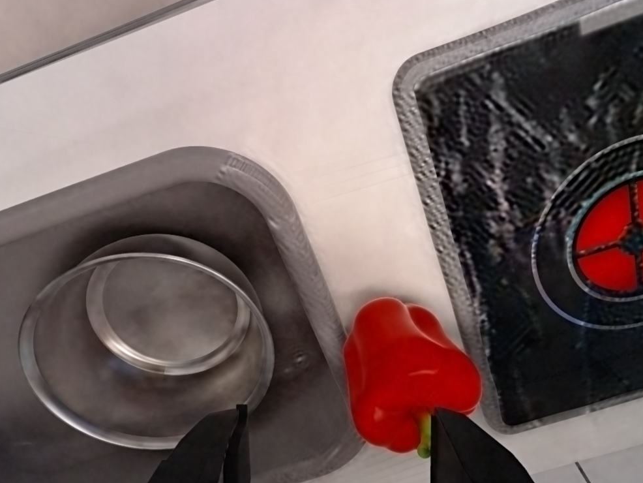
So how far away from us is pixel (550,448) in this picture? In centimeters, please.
27.7
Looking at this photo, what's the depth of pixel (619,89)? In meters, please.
0.198
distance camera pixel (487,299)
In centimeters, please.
23.3
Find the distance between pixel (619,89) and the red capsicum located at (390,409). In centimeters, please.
14.6
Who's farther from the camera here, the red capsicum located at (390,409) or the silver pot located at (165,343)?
silver pot
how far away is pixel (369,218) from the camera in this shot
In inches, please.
8.6
